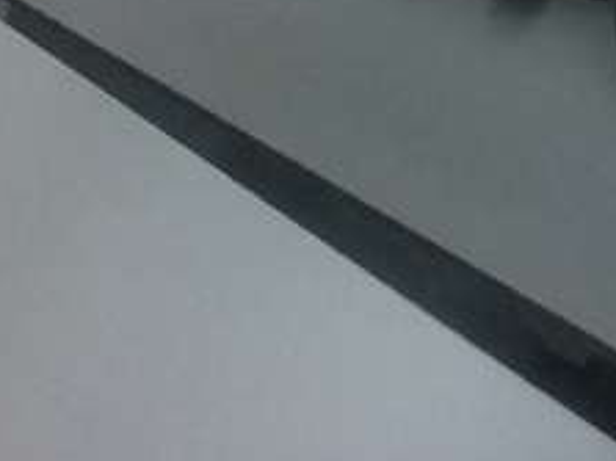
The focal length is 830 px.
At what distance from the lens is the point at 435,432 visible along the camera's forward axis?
0.451ft

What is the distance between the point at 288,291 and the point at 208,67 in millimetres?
96

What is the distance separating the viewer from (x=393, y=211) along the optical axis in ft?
0.635

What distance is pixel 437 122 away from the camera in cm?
19.6

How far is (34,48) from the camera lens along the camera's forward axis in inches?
8.15

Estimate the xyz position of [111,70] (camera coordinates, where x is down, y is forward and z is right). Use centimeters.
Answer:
(-24.5, 127.6, -29.1)

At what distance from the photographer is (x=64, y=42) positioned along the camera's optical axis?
52.66 inches

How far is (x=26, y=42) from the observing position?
8.22 inches

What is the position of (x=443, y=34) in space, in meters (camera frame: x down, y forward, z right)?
(-0.050, 0.203, 0.034)

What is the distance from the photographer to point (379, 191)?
197 millimetres

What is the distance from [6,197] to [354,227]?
83.7 centimetres

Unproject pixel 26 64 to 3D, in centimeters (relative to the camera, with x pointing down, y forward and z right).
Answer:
(-4.1, 20.6, -6.7)

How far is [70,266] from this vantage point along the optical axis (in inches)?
7.06

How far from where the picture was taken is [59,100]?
19.7 cm
